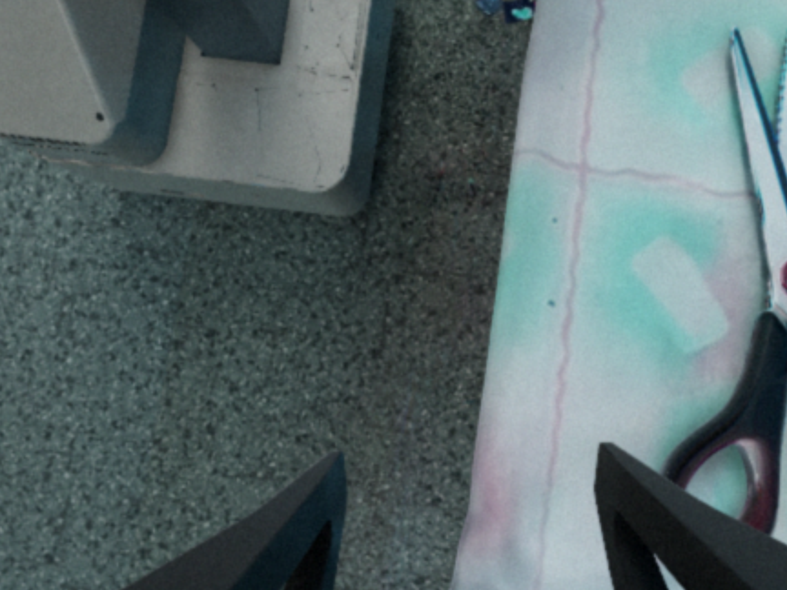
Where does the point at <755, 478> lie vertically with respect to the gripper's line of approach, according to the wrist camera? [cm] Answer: Down 4.1 cm.
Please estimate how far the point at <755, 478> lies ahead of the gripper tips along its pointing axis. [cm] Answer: Around 4.5 cm.
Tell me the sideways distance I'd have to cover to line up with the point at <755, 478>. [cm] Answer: Right 9.6 cm.
